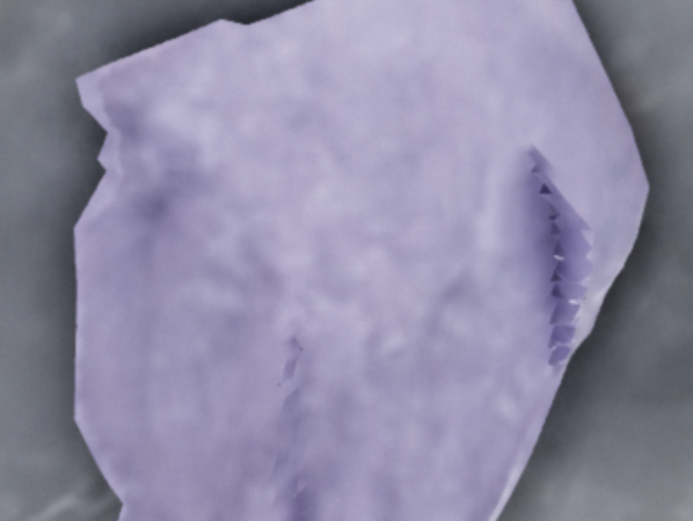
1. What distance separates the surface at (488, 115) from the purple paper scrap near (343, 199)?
1.4 cm
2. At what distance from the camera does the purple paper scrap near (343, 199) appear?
9.9 cm
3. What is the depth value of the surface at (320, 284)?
10.1 cm
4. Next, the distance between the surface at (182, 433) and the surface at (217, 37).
3.4 cm
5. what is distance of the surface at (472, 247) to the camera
9.8 cm
